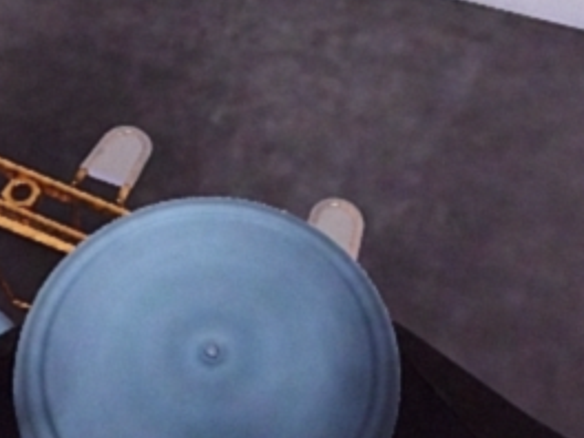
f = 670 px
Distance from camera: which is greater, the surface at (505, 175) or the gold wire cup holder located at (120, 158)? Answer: the surface at (505, 175)
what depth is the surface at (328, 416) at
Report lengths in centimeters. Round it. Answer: 10 centimeters
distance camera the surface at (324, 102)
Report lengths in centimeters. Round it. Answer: 44 centimeters
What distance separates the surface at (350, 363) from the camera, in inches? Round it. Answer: 4 inches
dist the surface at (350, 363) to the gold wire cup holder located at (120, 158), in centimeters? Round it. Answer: 15 centimeters
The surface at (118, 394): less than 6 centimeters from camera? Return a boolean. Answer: false
